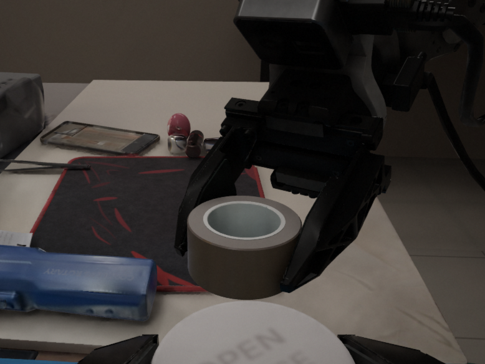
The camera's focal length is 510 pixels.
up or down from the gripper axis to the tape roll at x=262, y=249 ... Down.
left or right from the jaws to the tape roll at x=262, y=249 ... Right.
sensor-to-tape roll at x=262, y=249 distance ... 0.198 m.
